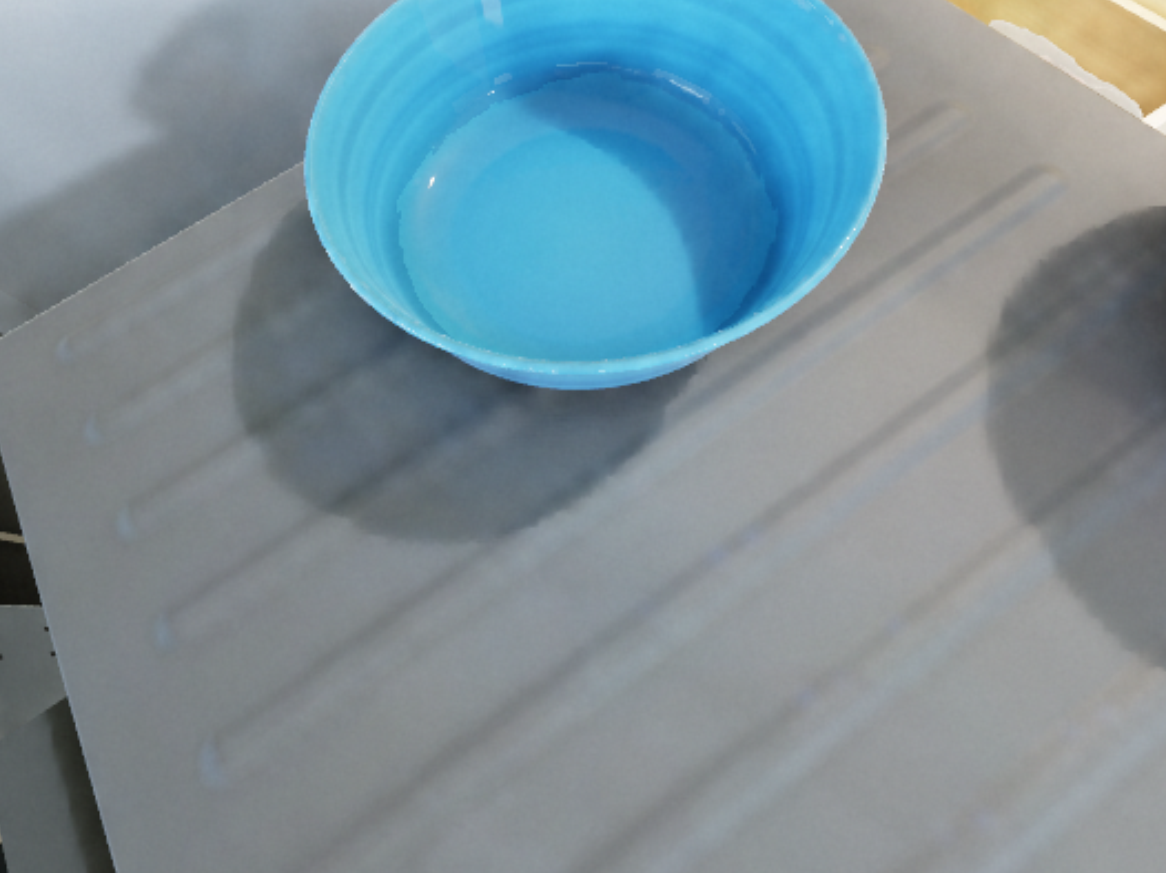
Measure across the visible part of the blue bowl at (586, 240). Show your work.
True span ≈ 11.5 cm
Edge pixels: (343, 279), (846, 27)
Span in the image = √((846 − 343)² + (279 − 27)²) = 563 px
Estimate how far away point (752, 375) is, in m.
0.138
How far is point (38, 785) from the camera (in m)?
0.144
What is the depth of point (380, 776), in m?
0.117
